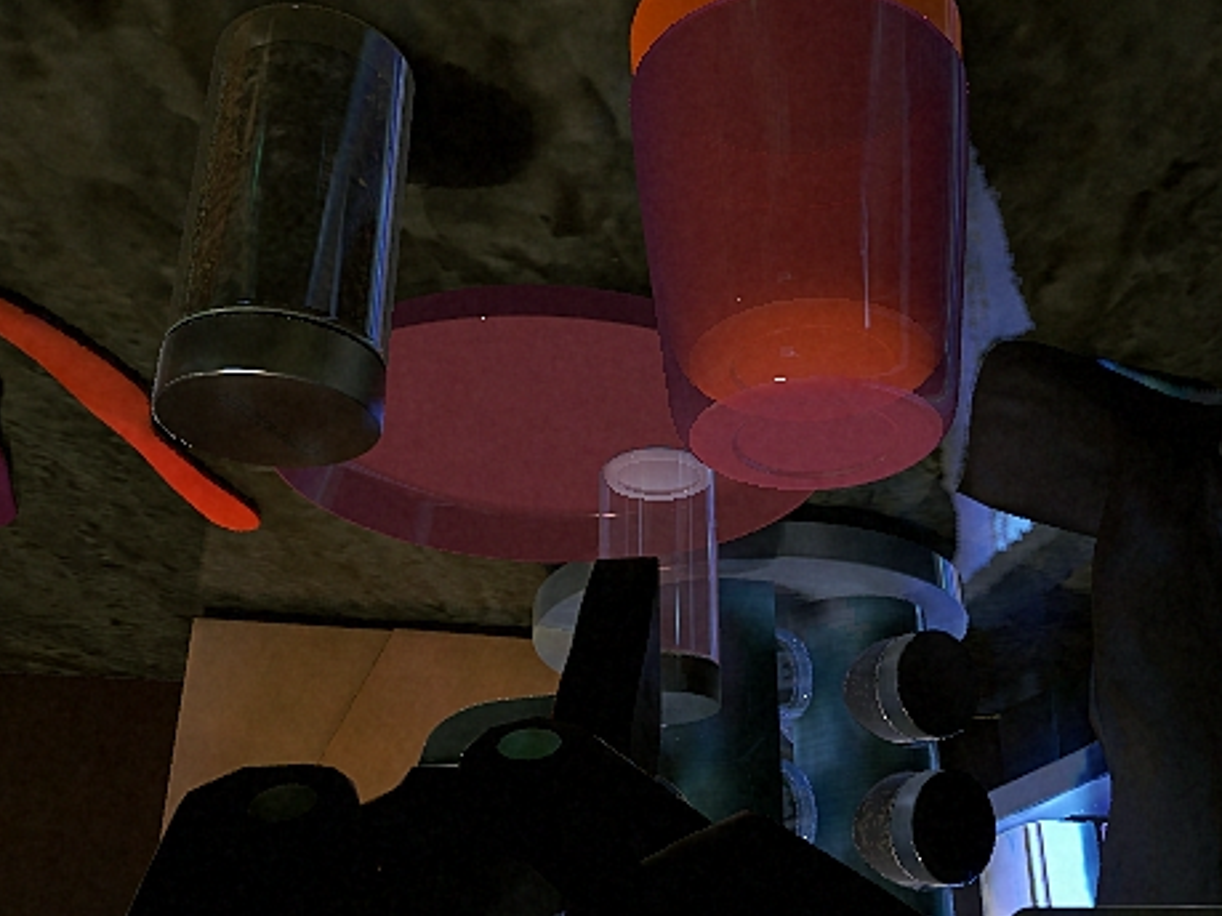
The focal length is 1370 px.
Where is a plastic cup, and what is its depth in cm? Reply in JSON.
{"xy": [853, 134], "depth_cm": 26.4}
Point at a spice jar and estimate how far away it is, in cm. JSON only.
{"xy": [959, 840], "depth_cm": 52.3}
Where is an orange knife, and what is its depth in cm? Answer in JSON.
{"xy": [35, 328], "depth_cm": 40.0}
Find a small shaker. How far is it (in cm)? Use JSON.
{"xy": [302, 219], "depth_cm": 27.2}
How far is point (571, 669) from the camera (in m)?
0.129
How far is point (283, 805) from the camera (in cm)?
10.3
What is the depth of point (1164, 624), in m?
0.481
